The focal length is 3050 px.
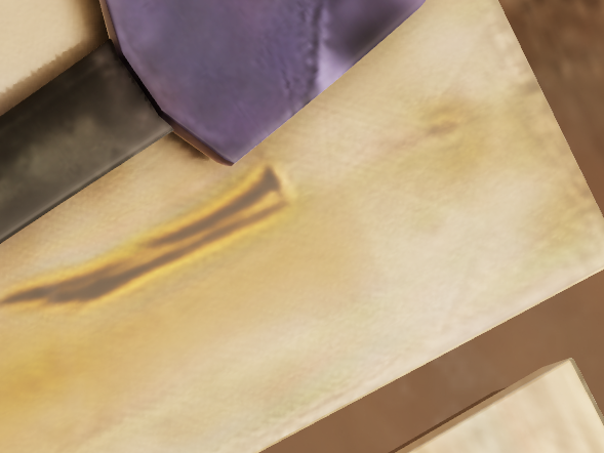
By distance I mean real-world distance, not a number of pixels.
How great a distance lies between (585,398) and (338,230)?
0.412 ft

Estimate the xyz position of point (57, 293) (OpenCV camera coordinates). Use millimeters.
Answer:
(-67, 18, 838)

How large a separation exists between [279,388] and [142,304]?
4.7 centimetres

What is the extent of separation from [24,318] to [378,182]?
11.8 centimetres

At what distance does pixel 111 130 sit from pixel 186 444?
0.089 m

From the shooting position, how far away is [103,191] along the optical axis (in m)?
0.849

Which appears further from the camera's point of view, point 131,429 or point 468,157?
point 468,157

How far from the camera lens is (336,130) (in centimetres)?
88.4

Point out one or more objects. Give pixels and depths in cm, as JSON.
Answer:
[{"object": "black handled spatula", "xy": [183, 55], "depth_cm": 85.4}]

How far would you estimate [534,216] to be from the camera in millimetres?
907

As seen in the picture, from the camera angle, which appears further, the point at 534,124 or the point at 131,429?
the point at 534,124

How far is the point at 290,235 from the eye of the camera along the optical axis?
2.858 feet

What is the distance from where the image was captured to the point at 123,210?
2.791 ft

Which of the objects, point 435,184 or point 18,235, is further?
point 435,184

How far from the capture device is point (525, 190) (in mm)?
907

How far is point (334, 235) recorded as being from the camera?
0.877 metres

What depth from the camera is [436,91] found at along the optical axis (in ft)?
2.954

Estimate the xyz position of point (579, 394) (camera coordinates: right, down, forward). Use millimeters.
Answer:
(87, 53, 960)
